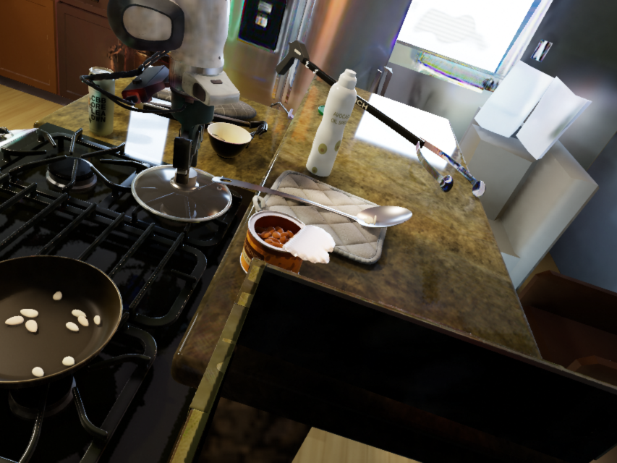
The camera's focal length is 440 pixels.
Q1. Please compute the straight-line distance between the white spray bottle at (332, 116) and the black bowl at (233, 140). Use inches. Digits only.
A1. 18.5

Q2. Please compute the straight-line distance between pixel (586, 194) and the black stove at (9, 153). Use inches. Digits only.
A2. 85.4

Q3. Please compute the straight-line distance between pixel (229, 252) and pixel (41, 262). Use inches. Digits only.
A3. 10.3

